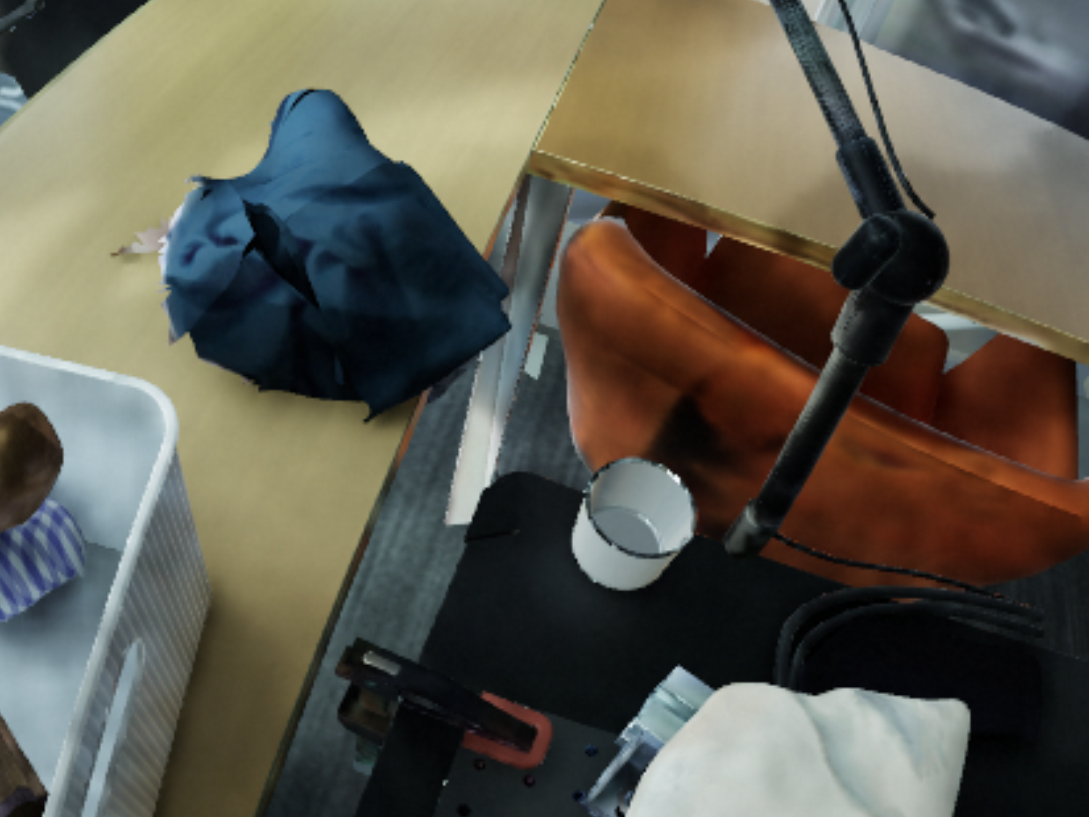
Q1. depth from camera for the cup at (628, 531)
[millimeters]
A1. 512 millimetres

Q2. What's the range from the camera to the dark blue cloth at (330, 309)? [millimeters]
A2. 494 millimetres

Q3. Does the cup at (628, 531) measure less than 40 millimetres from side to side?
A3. no

